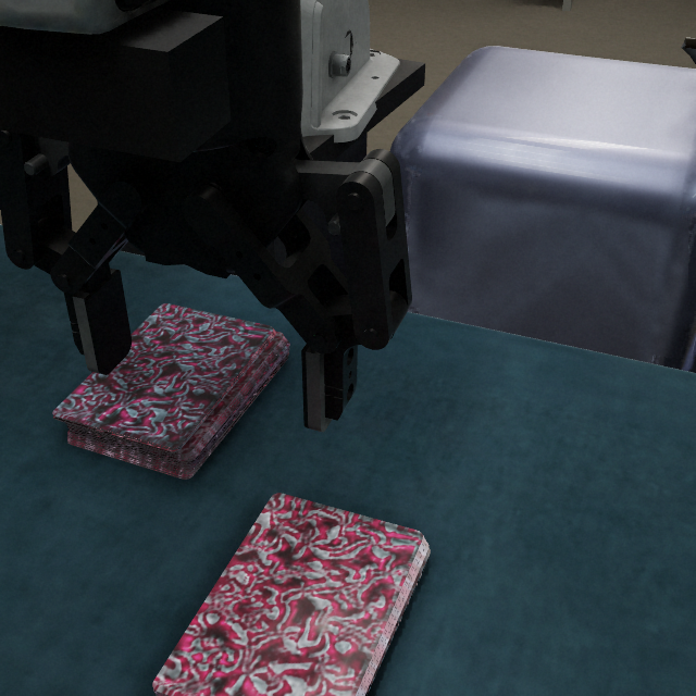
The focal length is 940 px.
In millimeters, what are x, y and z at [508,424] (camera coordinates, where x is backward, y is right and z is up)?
(-391, 66, -32)

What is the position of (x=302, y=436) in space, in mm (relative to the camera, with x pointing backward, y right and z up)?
(-385, -18, -36)

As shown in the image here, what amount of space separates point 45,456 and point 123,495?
4.2 cm

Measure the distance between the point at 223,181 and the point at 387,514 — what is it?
0.137 metres

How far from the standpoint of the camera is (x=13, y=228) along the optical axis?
338 mm

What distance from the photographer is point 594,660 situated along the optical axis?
297 mm

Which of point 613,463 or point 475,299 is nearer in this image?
point 613,463

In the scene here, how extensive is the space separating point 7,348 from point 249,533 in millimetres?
175

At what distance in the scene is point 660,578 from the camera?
1.064ft

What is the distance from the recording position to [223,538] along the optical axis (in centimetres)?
33.8

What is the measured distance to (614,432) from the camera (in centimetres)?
38.8

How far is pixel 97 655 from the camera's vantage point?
0.298m

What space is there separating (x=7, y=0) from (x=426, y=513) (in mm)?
227

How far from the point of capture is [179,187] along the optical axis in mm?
301

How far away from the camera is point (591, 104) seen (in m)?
0.610

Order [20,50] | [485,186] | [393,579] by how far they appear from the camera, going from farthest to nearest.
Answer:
[485,186] > [393,579] > [20,50]

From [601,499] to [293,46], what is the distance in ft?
0.656

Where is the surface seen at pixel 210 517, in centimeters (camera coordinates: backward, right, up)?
(-34.7, -5.1, -6.2)

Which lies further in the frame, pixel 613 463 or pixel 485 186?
pixel 485 186

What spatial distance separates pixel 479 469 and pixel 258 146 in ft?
0.521

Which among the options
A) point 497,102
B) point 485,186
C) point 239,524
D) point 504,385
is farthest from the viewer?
point 497,102

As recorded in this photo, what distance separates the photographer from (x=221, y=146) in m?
0.269

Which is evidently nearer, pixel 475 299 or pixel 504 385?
pixel 504 385
